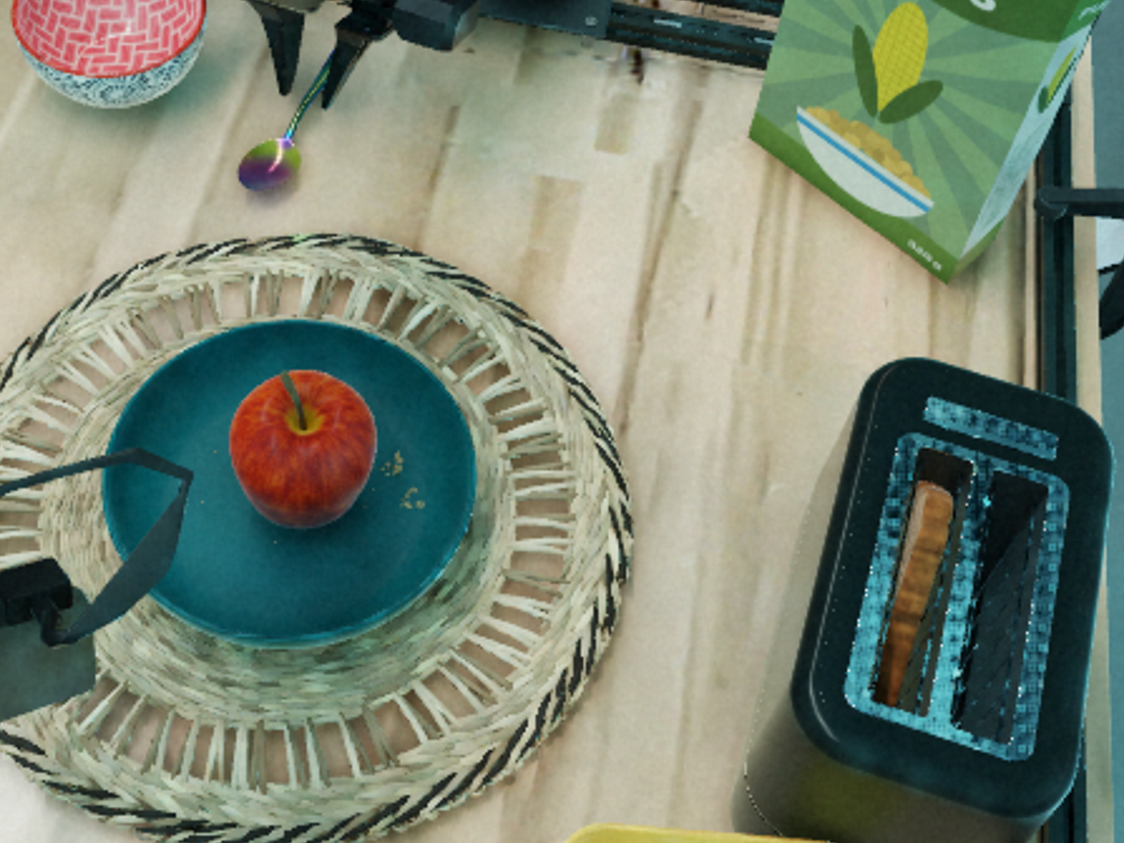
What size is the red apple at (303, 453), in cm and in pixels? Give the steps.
Physical span ≈ 8.2 cm
Opposite edges: (303, 370), (303, 527)
Span in the image = 527 - 370 = 157 px
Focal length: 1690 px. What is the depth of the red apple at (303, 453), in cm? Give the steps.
Depth = focal length · physical span / span in the image = 1690 · 8.2 / 157 = 88.3 cm
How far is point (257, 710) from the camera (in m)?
0.850
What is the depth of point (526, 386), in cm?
98.2
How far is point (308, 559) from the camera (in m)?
0.896
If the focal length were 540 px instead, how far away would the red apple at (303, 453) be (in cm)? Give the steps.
Depth = focal length · physical span / span in the image = 540 · 8.2 / 157 = 28.2 cm
